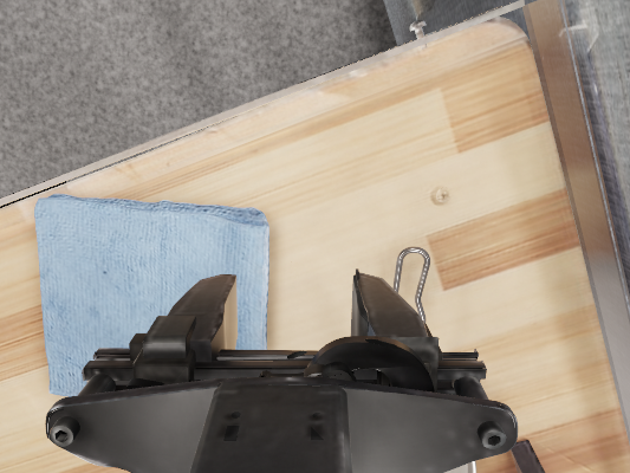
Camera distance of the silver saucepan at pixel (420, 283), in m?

About 0.231 m.

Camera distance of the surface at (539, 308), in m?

About 0.263 m.

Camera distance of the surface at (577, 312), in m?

About 0.264 m.

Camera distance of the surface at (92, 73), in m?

About 0.808 m.

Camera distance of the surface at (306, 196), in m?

About 0.248 m.

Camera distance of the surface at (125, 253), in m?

About 0.249 m.

